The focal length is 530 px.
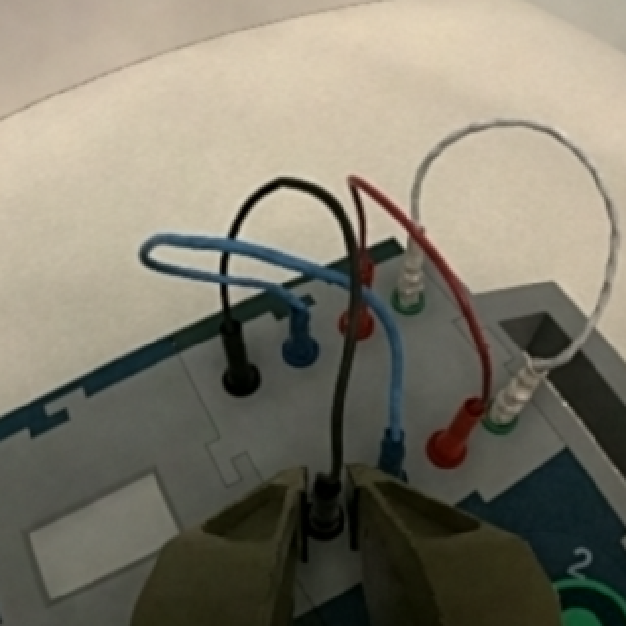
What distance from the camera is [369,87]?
1.456 ft

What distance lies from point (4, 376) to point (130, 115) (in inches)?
10.19

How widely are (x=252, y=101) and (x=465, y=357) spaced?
0.332 meters

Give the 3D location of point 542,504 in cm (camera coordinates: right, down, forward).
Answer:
(7.4, 6.1, 15.2)

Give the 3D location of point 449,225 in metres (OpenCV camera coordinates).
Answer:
(0.089, -0.058, 0.339)

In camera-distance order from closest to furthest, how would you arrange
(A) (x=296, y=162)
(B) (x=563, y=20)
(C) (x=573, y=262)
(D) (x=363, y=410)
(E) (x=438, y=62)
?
(D) (x=363, y=410) < (C) (x=573, y=262) < (A) (x=296, y=162) < (E) (x=438, y=62) < (B) (x=563, y=20)

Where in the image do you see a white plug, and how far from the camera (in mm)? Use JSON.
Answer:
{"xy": [518, 384], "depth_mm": 156}

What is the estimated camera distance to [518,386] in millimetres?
156

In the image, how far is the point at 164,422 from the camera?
0.172 metres

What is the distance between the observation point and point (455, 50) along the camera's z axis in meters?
0.499

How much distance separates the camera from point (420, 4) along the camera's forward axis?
1.895ft

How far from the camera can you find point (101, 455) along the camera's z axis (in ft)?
0.538

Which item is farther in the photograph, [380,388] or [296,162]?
[296,162]

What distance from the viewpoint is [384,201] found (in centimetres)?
11.2

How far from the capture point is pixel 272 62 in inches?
18.70

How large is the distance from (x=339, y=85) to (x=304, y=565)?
1.347 feet

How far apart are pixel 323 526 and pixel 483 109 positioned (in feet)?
1.312

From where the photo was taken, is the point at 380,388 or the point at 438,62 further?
the point at 438,62
